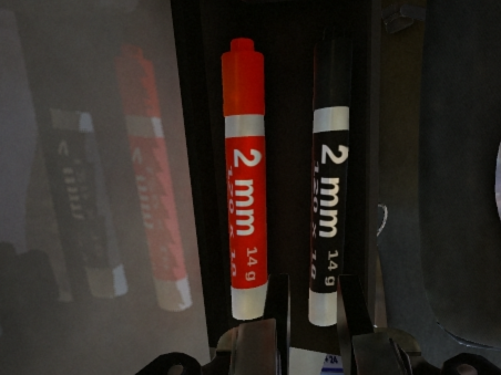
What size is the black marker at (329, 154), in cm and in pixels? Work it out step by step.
Physical size ~ 12.2 cm
Opposite edges: (326, 326), (333, 24)
Size in pixels = sqrt((333 - 326)**2 + (326 - 24)**2) = 302 px
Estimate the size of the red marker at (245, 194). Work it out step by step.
Physical size ~ 12.2 cm
Opposite edges: (242, 37), (248, 319)
Size in pixels = sqrt((248 - 242)**2 + (319 - 37)**2) = 282 px
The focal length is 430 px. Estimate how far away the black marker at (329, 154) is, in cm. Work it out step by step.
Depth = focal length * physical size / size in pixels = 430 * 12.2 / 302 = 17.4 cm
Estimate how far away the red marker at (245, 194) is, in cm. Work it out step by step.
Depth = focal length * physical size / size in pixels = 430 * 12.2 / 282 = 18.6 cm
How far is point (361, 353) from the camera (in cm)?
9.5
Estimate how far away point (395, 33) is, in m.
0.976
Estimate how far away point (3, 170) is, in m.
0.102
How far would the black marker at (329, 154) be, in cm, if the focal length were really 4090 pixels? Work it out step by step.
Depth = focal length * physical size / size in pixels = 4090 * 12.2 / 302 = 165.2 cm
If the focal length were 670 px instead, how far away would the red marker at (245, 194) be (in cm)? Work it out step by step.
Depth = focal length * physical size / size in pixels = 670 * 12.2 / 282 = 29.0 cm
